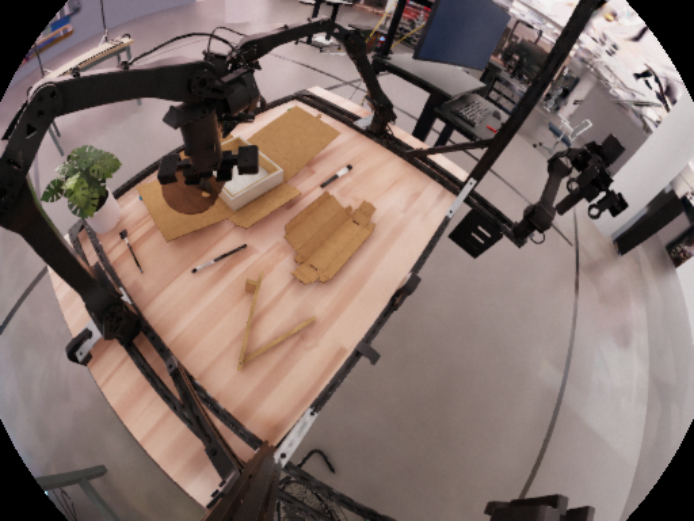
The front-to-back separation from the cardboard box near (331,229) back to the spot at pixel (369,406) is 57.5 centimetres.
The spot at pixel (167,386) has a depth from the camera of 36.5 centimetres.
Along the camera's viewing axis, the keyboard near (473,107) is 111.4 centimetres out.
